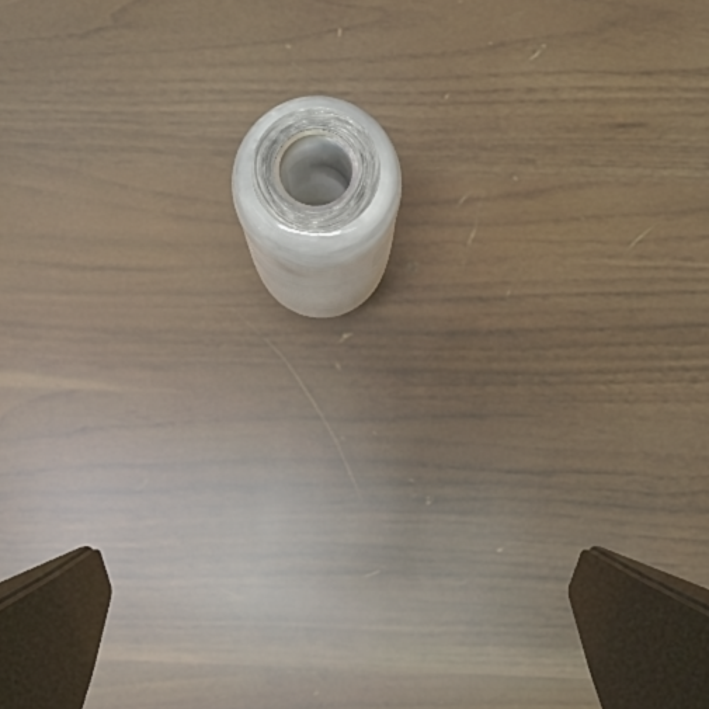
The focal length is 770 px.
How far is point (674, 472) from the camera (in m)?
0.304
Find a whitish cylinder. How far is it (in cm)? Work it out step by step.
Location: (284, 176)
Endpoints: (234, 207), (400, 207)
Size in pixels = 400 − 234 = 166 px
Real size ≈ 4.7 cm
Distance = focal length × real size ÷ size in pixels = 770 × 4.7 ÷ 166 = 21.8 cm
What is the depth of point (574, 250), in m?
0.313
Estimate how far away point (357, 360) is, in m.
0.310
